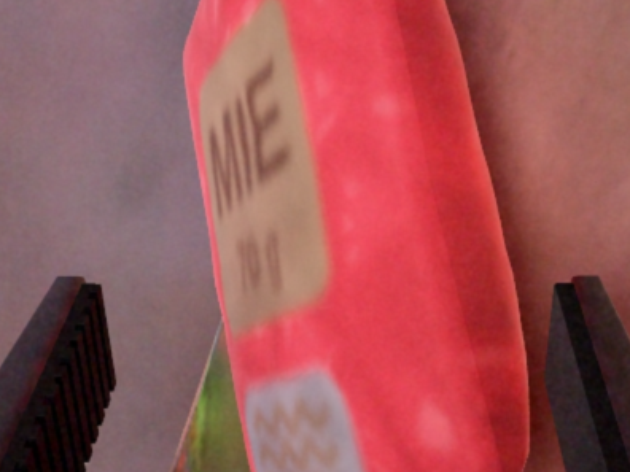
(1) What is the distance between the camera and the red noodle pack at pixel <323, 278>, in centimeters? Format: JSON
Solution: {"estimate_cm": 19.1}
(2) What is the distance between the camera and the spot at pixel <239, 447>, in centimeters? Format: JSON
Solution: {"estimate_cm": 29.6}
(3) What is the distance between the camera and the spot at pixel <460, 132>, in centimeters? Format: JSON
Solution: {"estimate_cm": 19.4}
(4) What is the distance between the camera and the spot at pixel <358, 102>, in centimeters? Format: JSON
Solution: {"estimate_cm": 18.5}
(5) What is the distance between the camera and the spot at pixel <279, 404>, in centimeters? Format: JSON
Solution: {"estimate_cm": 21.4}
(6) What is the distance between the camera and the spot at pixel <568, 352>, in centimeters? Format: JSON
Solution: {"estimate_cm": 14.9}
